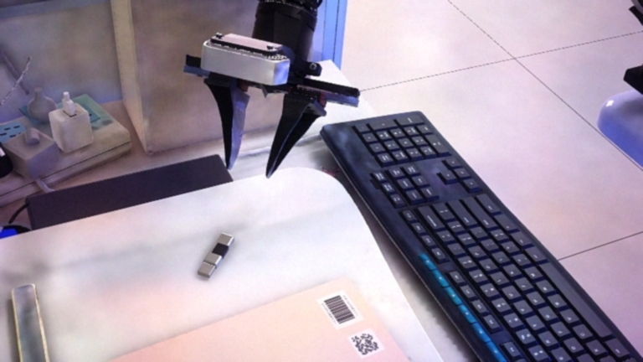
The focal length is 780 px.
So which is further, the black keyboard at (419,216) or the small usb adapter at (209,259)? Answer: The black keyboard
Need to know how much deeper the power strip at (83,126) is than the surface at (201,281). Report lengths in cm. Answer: 15.3 centimetres
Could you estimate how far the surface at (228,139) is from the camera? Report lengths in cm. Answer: 71.9 centimetres
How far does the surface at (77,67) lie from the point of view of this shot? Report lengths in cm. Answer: 92.5 centimetres
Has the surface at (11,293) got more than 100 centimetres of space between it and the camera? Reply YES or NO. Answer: NO
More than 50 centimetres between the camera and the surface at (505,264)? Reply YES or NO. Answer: YES
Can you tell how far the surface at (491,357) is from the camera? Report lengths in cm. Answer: 68.9 centimetres
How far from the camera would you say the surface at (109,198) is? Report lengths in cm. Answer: 76.2 centimetres
